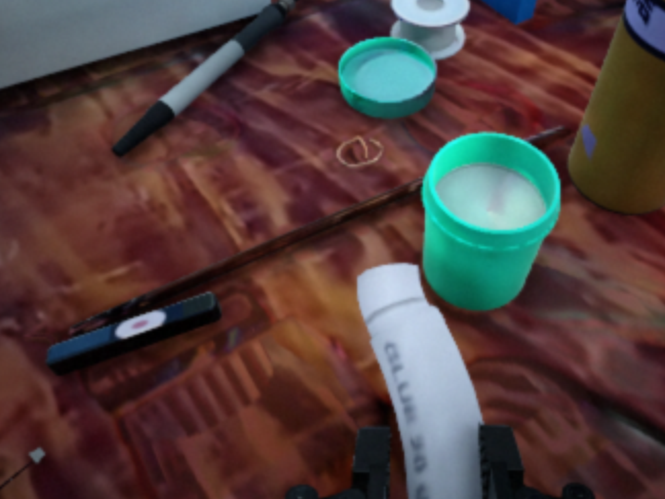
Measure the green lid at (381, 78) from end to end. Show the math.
Real span ~ 6.7 cm
Edges: (339, 78), (437, 78)
Span in pixels = 437 - 339 = 98 px
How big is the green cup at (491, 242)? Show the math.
Real span ~ 8.9 cm
Edges: (491, 133), (491, 309)
Span in pixels = 309 - 133 = 176 px
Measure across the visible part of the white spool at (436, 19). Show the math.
Real span ~ 4.5 cm
Edges: (396, 18), (461, 21)
Span in pixels = sqrt((461 - 396)**2 + (21 - 18)**2) = 65 px
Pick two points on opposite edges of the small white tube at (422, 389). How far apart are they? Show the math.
Real span ~ 2.4 cm
Edges: (390, 398), (469, 378)
Span in pixels = sqrt((469 - 390)**2 + (398 - 378)**2) = 81 px
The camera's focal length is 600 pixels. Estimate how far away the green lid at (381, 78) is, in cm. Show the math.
Depth = focal length * real span / span in pixels = 600 * 6.7 / 98 = 41.0 cm
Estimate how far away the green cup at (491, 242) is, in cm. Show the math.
Depth = focal length * real span / span in pixels = 600 * 8.9 / 176 = 30.3 cm
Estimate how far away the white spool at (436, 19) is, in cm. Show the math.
Depth = focal length * real span / span in pixels = 600 * 4.5 / 65 = 41.5 cm
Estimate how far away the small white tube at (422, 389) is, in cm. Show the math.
Depth = focal length * real span / span in pixels = 600 * 2.4 / 81 = 17.8 cm
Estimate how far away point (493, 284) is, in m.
0.287
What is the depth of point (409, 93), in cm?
39.7
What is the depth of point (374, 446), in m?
0.152
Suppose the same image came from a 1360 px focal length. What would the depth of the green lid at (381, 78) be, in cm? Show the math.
Depth = focal length * real span / span in pixels = 1360 * 6.7 / 98 = 93.0 cm
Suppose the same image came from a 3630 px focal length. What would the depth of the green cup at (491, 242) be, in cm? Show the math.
Depth = focal length * real span / span in pixels = 3630 * 8.9 / 176 = 183.6 cm
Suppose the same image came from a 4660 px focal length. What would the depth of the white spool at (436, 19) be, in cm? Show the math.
Depth = focal length * real span / span in pixels = 4660 * 4.5 / 65 = 322.6 cm
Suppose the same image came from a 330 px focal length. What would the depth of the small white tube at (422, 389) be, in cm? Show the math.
Depth = focal length * real span / span in pixels = 330 * 2.4 / 81 = 9.8 cm
